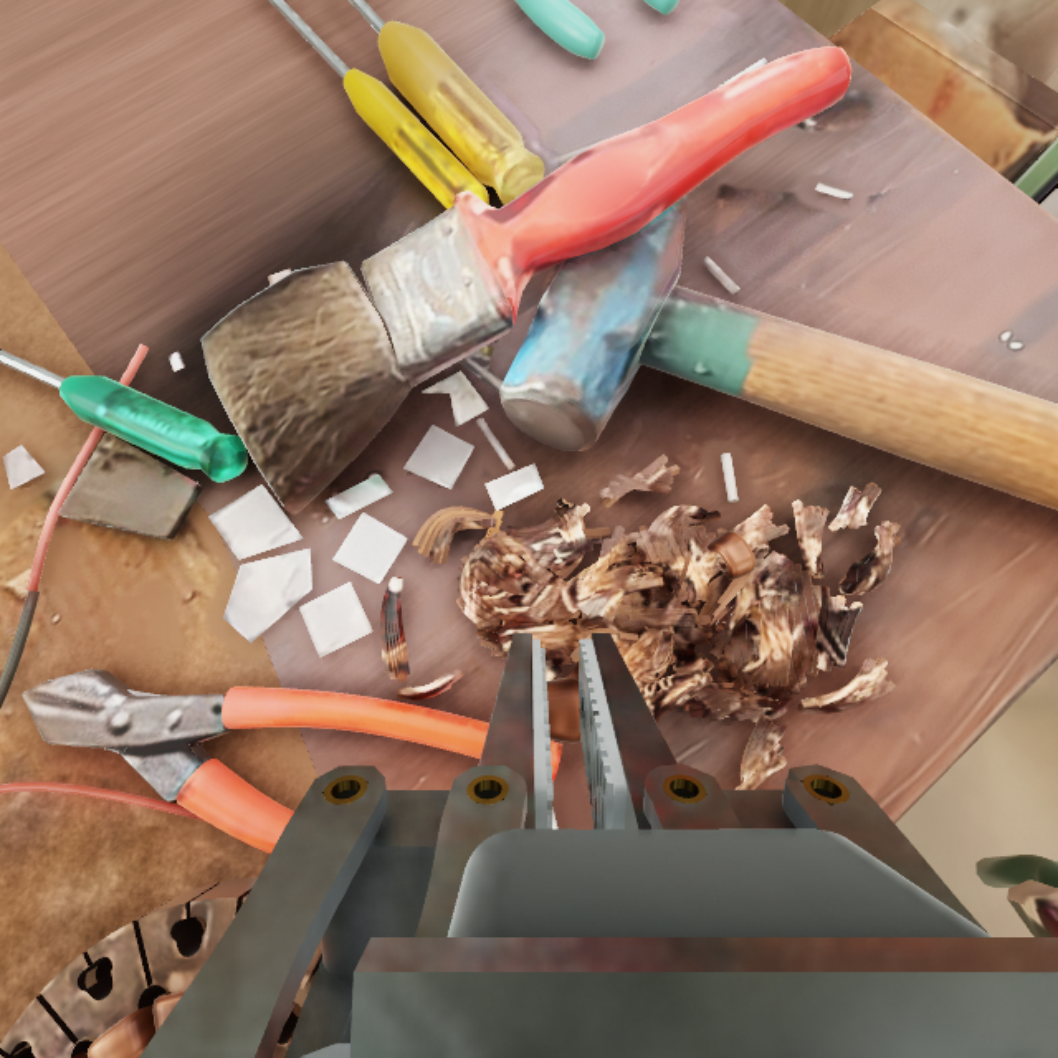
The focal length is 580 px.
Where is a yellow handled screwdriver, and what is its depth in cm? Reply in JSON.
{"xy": [457, 121], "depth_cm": 23.2}
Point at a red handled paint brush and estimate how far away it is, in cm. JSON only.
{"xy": [460, 270], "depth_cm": 19.0}
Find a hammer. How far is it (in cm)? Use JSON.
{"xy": [597, 309], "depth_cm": 18.9}
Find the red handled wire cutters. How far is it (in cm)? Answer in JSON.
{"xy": [176, 723], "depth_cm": 18.2}
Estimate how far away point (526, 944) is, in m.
0.019
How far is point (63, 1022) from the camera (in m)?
0.153
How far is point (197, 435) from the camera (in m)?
0.200
